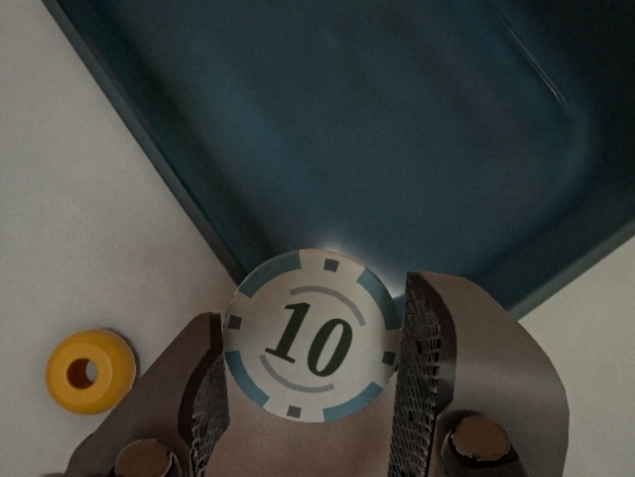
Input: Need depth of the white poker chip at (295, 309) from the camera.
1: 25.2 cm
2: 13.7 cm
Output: 2
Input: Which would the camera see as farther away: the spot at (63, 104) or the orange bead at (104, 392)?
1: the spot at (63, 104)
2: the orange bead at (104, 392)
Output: 1
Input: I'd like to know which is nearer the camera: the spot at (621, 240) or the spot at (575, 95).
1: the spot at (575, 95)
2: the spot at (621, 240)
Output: 2
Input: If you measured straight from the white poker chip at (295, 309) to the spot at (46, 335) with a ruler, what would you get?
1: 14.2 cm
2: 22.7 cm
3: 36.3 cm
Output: 1
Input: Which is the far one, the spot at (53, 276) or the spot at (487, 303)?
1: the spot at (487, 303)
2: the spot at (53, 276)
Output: 2
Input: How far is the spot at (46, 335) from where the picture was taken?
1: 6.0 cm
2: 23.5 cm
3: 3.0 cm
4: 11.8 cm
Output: 2
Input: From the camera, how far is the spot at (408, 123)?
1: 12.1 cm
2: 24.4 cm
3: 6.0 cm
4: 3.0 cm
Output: 2
